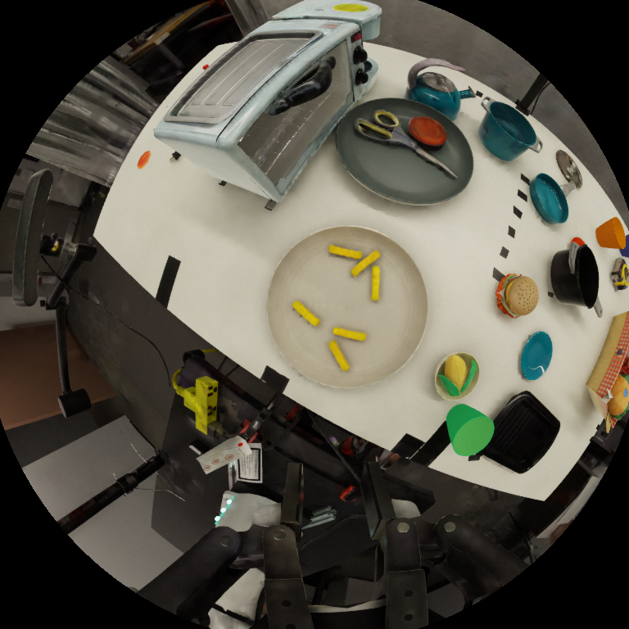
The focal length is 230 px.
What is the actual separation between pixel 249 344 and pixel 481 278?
0.433 meters

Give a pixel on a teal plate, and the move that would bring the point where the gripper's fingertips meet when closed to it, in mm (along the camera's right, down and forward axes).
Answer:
(540,341), offset (438, -30, 190)

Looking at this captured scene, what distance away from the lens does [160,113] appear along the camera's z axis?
1.421 feet

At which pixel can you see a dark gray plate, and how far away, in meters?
(378,161), 0.330 meters

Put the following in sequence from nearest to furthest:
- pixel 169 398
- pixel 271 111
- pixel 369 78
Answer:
pixel 271 111 < pixel 369 78 < pixel 169 398

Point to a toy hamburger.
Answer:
[517, 290]

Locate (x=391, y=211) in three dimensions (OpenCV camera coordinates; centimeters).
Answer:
(12.8, -17.2, 34.0)

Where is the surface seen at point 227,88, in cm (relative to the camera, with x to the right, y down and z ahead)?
(-11.6, -29.9, 17.9)

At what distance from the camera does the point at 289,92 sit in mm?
168

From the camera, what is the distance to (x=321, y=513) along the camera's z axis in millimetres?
332

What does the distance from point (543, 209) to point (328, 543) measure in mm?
902

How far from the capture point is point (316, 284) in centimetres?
36.8

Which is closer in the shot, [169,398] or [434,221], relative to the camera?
[434,221]

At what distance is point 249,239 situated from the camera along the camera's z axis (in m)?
0.392

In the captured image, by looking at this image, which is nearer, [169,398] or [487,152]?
[487,152]

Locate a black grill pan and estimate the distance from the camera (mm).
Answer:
(532, 423), 297 mm

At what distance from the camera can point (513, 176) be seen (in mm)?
276

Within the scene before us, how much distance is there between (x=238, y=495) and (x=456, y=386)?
1.444ft

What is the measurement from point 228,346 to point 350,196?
35.2cm

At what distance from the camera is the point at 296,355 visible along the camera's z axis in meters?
0.372

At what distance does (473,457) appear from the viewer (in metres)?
0.333

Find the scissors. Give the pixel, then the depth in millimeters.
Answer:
(391,138), 306 millimeters
